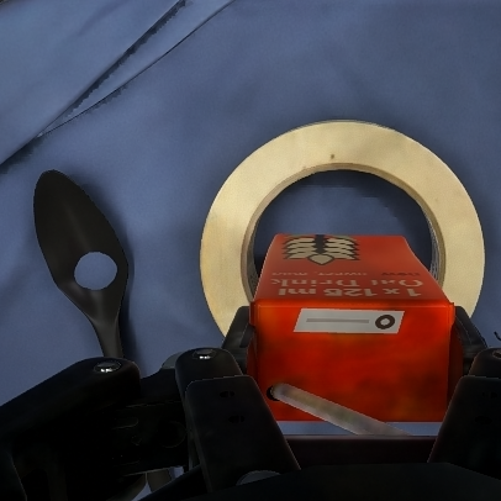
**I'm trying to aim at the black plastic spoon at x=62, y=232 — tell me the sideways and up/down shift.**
12.0 cm to the left, then 0.9 cm up

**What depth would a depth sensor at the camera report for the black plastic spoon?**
28.9 cm

